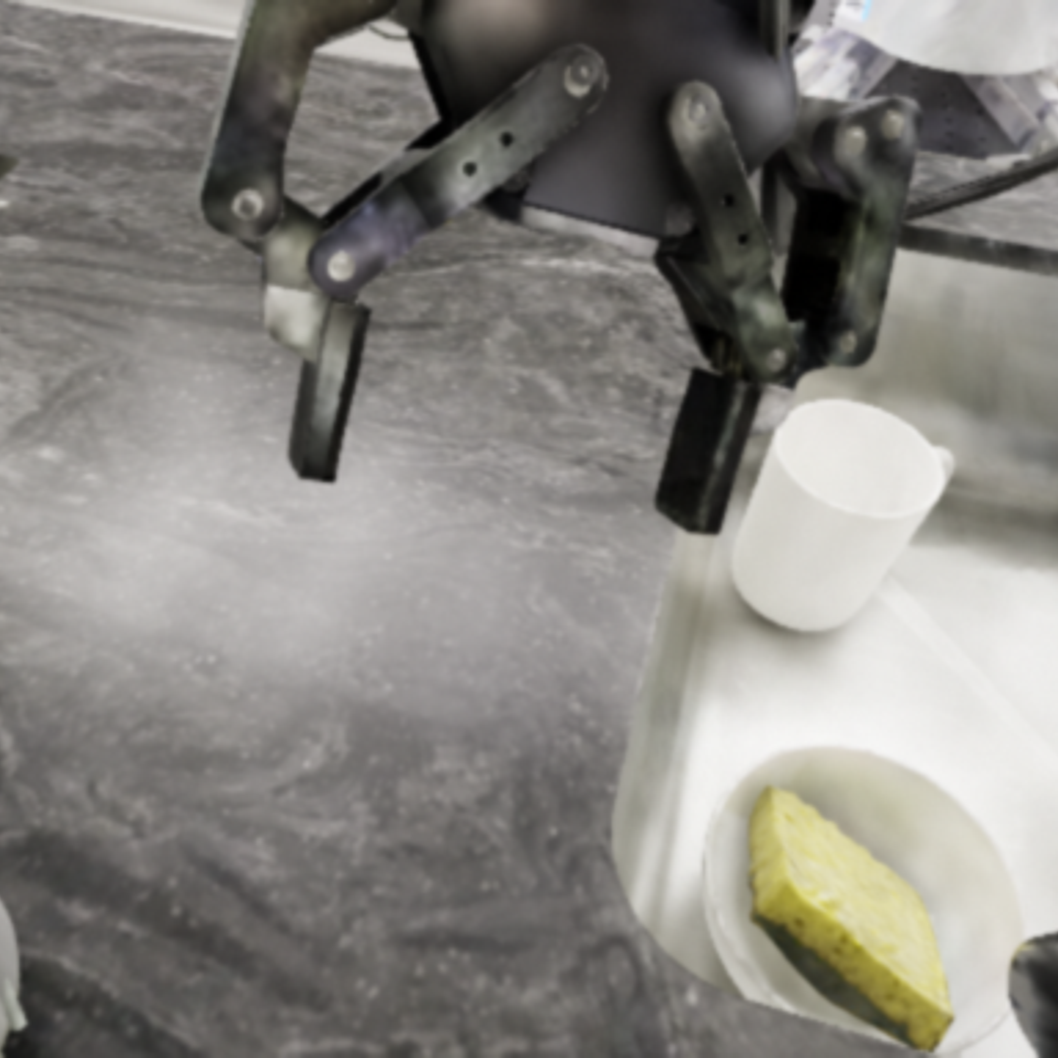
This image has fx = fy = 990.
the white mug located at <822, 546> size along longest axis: 12 centimeters
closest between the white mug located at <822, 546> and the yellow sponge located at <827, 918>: the yellow sponge
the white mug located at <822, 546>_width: 8 centimeters
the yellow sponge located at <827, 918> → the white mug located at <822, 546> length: 18 centimeters
